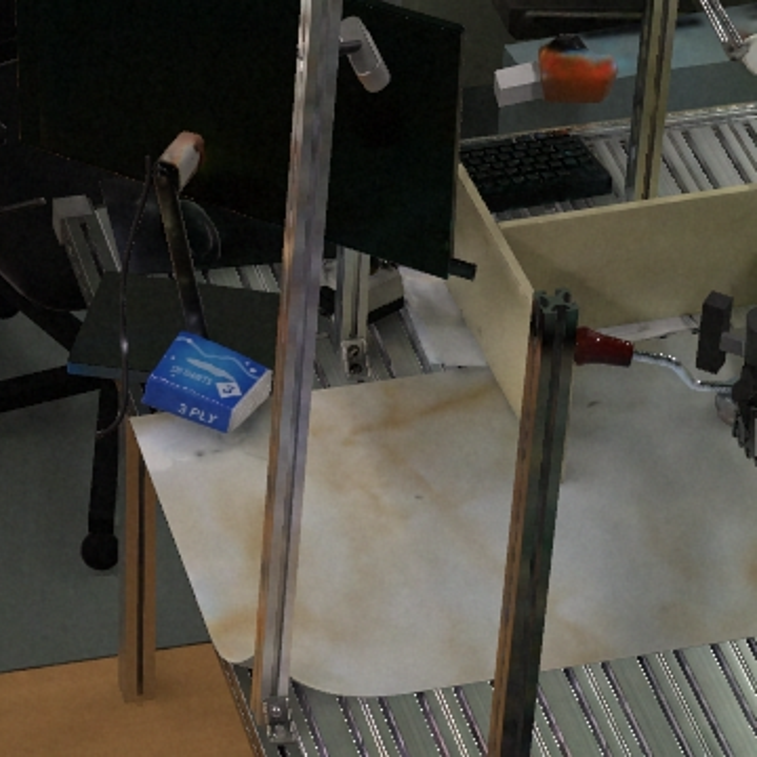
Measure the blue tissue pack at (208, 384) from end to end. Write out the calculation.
Physical size ~ 12.0 cm
Edge pixels: (158, 364), (258, 404)
Size in the image = sqrt((258 - 158)**2 + (404 - 364)**2) = 108 px
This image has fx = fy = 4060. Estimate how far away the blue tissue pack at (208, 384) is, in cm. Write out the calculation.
Distance from the camera = focal length * physical size / size in the image = 4060 * 12.0 / 108 = 451.1 cm
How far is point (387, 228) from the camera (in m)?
4.413
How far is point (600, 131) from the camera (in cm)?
494.4
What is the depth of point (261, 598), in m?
4.057
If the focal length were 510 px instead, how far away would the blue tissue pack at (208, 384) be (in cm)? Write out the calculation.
Distance from the camera = focal length * physical size / size in the image = 510 * 12.0 / 108 = 56.7 cm
